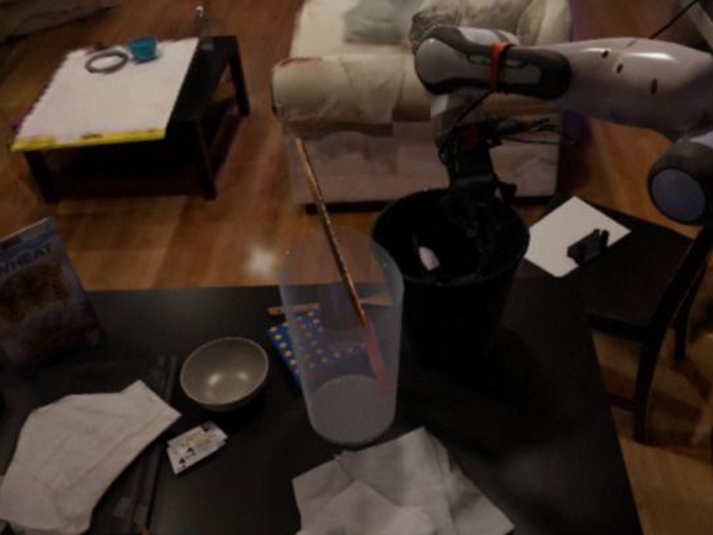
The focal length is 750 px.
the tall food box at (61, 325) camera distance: 1.5m.
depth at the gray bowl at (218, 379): 1.5m.
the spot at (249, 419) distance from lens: 1.4m.
